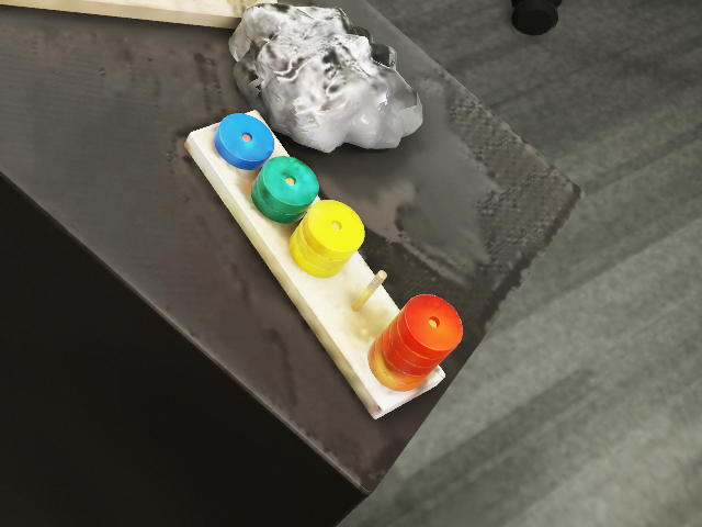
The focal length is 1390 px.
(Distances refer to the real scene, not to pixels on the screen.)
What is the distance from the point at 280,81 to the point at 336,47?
0.046 meters

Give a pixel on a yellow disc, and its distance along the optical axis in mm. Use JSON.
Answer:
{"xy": [353, 235], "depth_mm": 807}

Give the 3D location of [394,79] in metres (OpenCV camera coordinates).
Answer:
(0.028, -0.118, 0.897)

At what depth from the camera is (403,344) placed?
2.519 feet

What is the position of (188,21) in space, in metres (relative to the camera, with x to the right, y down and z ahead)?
(-0.105, -0.156, 0.898)

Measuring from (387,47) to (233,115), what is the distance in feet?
0.436

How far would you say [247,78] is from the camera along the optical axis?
2.868 ft

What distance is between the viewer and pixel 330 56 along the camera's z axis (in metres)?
0.874

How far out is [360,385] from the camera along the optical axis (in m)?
0.796

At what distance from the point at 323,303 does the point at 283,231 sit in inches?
2.03

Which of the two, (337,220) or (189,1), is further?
(189,1)

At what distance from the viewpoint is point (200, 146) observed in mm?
836

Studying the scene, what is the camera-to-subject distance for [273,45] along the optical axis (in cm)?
86.8

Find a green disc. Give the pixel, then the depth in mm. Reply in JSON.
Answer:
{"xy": [304, 188], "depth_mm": 824}

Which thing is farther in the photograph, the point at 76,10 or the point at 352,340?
the point at 76,10

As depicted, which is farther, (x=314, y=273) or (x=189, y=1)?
(x=189, y=1)

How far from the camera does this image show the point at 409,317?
30.11 inches

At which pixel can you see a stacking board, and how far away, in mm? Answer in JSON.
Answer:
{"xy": [350, 299], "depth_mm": 821}

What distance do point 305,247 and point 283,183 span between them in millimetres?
43

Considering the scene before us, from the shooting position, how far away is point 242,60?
879 mm

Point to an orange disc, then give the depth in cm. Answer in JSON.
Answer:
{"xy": [378, 374], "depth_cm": 79.4}
